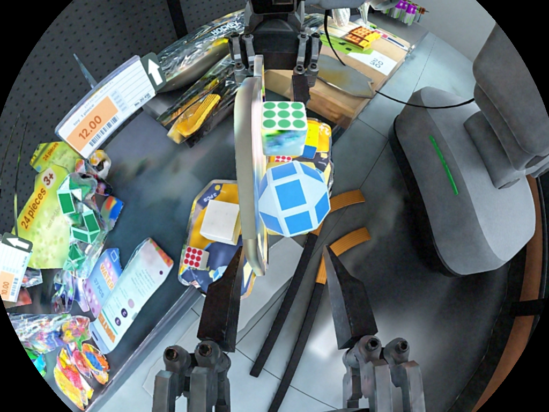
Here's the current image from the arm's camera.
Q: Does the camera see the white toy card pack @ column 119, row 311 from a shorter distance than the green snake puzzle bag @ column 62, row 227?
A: nope
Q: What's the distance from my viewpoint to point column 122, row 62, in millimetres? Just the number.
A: 304
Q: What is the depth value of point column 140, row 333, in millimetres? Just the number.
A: 263
